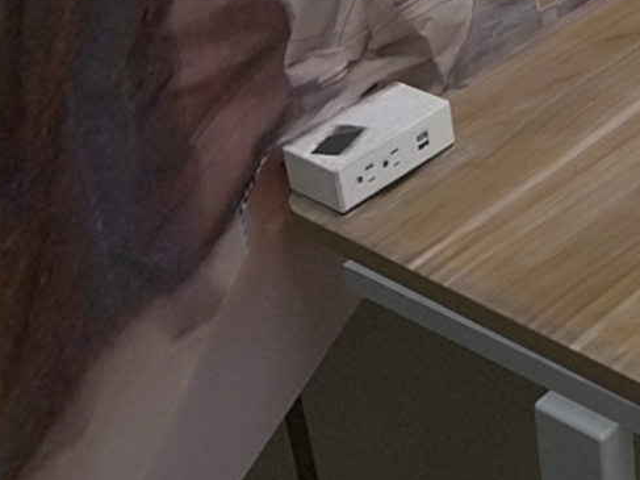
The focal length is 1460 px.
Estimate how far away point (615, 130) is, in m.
1.33
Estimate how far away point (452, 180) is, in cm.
128.4
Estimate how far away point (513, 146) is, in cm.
132.4
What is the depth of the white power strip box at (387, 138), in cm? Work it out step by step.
True span ≈ 15.6 cm
Endpoints: (297, 191), (449, 102)
Span in pixels = √((449 - 297)² + (191 - 102)²) = 176 px
Distance from the camera = focal length · true span / span in pixels = 1460 · 15.6 / 176 = 129.4 cm
